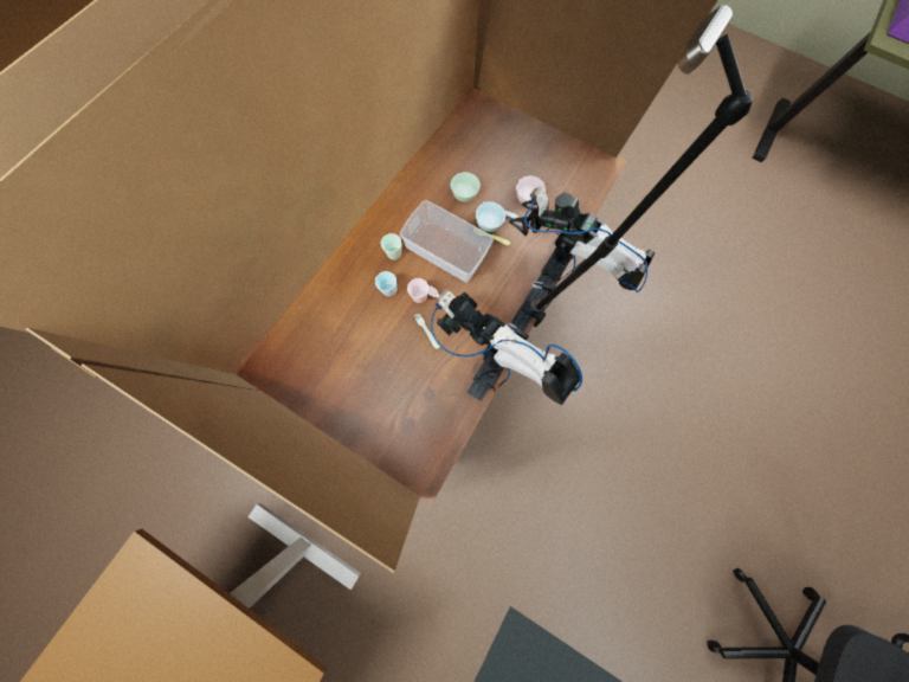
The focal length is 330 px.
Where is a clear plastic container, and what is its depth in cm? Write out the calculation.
Pixel: (437, 232)
Edges: (408, 218), (481, 261)
Span in the image = √((481 − 408)² + (261 − 218)²) = 85 px
Actual span ≈ 32.3 cm
Distance from the camera = focal length × actual span / span in the image = 330 × 32.3 / 85 = 125.4 cm
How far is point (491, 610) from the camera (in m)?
1.67
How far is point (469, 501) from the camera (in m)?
1.78
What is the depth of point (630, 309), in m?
2.06
